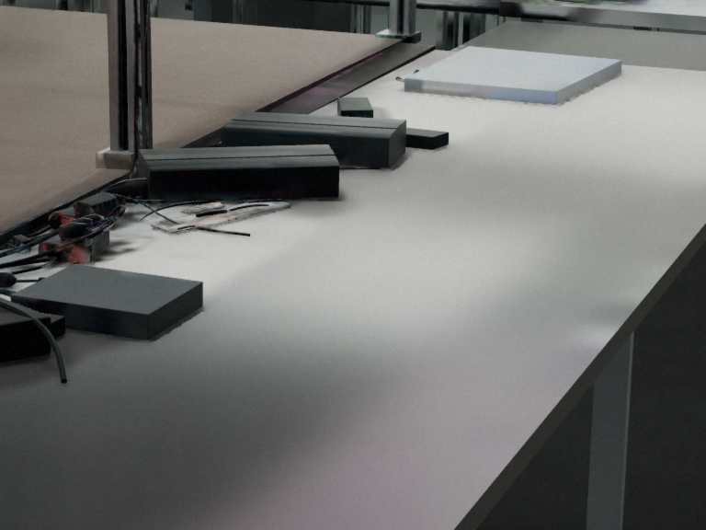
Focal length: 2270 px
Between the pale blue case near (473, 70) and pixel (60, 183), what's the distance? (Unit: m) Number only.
1.06
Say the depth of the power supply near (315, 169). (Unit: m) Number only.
2.93
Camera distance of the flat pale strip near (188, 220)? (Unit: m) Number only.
2.80
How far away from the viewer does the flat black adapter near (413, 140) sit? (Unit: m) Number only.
3.28
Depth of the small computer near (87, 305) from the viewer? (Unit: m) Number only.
2.33
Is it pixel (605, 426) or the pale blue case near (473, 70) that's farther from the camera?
pale blue case near (473, 70)
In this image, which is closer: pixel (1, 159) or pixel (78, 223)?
pixel (78, 223)
